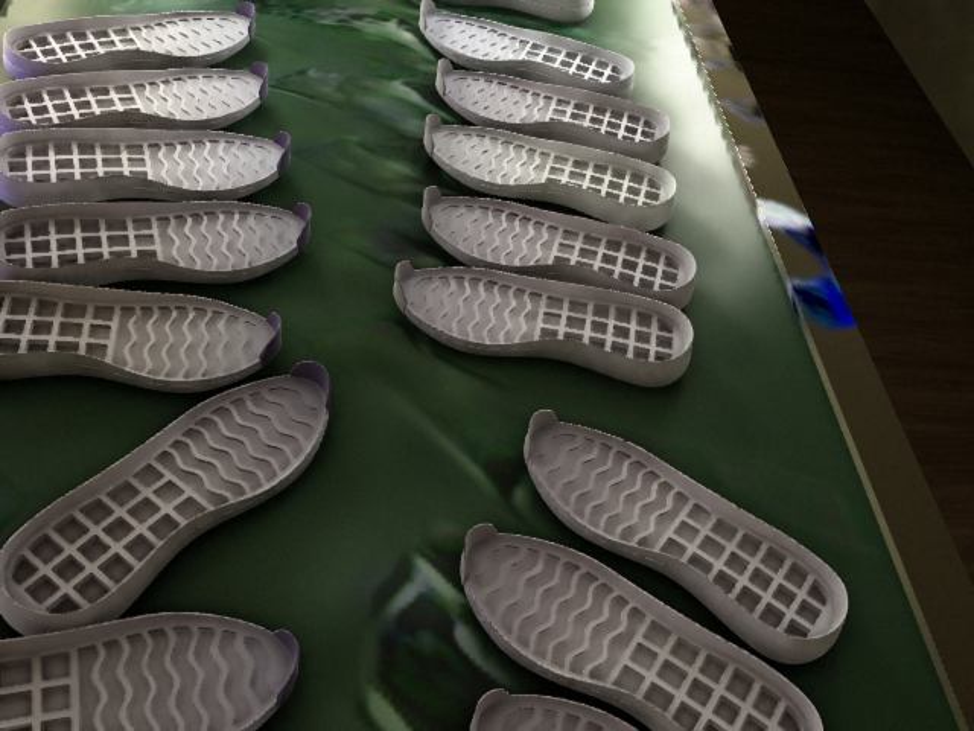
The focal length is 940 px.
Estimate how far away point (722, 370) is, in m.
0.717
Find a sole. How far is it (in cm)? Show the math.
Pixel: (594, 482)
Opposite edges: (528, 434), (838, 636)
Apparent span = sqrt((838 - 528)^2 + (636 - 434)^2) = 370 px
True span: about 22.6 cm
Distance from the camera = focal length * true span / apparent span = 940 * 22.6 / 370 = 57.4 cm
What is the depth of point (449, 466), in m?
0.618
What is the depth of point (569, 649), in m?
0.540
